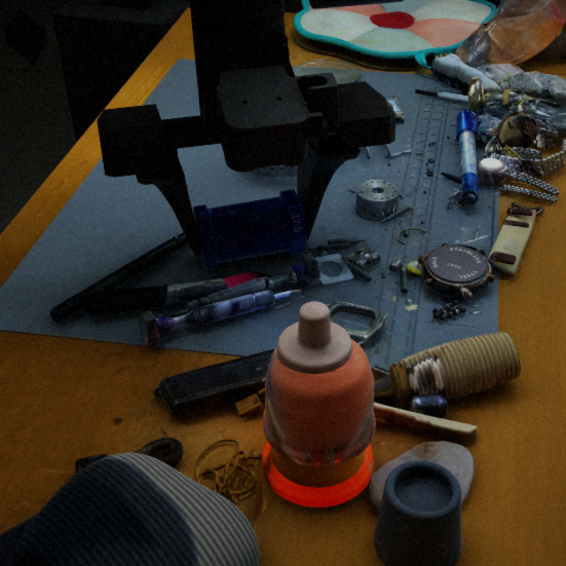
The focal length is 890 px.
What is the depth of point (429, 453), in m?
0.461
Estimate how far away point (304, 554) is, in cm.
42.2
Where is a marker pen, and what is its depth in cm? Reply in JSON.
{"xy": [468, 159], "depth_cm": 68.7}
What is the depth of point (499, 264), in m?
0.594
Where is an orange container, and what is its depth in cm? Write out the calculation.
Location: (313, 388)
Endpoints: (265, 403), (373, 405)
Span in the image = √((373 − 265)² + (405 − 403)²) = 108 px
Physical span ≈ 5.2 cm
Distance = focal length × physical span / span in the image = 890 × 5.2 / 108 = 42.9 cm
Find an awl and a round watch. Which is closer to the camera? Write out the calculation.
Awl: at (419, 371), depth ≈ 48.9 cm
Round watch: at (456, 270), depth ≈ 57.6 cm
Comparison: 48.9 < 57.6
Closer to the camera: awl
